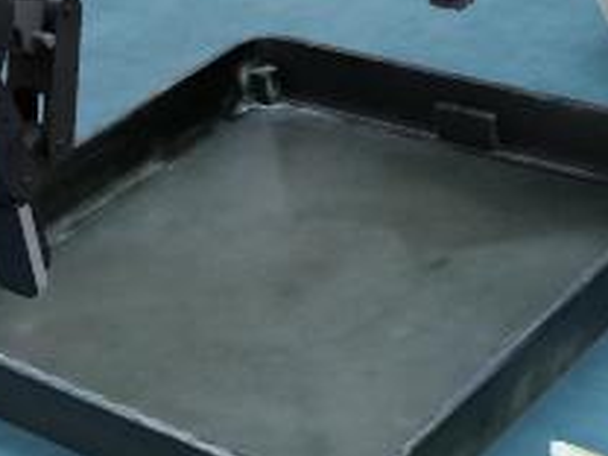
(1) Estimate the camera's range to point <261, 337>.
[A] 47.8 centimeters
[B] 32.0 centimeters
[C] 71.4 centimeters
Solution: C
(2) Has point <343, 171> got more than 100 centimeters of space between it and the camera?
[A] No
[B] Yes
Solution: A
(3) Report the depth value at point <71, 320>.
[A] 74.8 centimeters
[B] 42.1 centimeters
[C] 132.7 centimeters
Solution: A
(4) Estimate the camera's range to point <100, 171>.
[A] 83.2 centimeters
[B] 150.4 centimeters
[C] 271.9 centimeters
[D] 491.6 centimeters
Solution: A
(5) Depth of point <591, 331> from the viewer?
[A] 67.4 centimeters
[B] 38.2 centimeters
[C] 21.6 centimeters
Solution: A
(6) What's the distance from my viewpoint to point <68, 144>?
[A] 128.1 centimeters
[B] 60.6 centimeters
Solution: B
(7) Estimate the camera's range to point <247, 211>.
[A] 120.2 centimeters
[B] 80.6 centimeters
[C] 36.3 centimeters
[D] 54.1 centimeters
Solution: B
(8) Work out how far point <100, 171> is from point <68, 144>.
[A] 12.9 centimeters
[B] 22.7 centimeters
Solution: B
